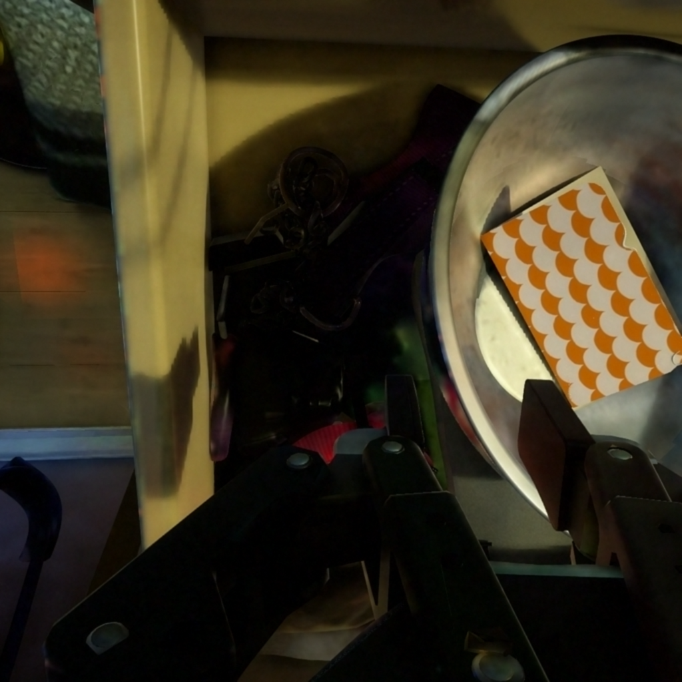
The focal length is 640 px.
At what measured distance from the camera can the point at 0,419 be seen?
3.888ft

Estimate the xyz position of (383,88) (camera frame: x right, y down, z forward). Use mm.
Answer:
(21, -126, 318)

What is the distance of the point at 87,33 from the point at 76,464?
27.66 inches

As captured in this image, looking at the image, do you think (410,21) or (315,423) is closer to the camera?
(410,21)

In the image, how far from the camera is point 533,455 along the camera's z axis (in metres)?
0.157

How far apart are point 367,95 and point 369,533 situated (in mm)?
253

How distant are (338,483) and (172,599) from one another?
0.043m

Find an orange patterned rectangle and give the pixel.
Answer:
[569, 252]

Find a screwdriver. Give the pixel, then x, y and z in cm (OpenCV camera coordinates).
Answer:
(226,406), at (-5.7, 3.3, 31.7)

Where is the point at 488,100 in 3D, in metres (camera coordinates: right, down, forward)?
(0.050, -0.081, 0.217)

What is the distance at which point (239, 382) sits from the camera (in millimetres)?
319

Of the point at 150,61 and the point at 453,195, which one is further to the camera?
the point at 453,195

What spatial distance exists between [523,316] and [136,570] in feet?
0.769

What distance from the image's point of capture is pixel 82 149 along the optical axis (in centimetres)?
96.0

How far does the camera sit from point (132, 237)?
177 millimetres

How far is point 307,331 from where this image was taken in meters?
0.358

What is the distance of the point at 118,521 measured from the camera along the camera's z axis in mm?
313

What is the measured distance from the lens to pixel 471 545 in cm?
9.0

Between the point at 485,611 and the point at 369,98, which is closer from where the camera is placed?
the point at 485,611
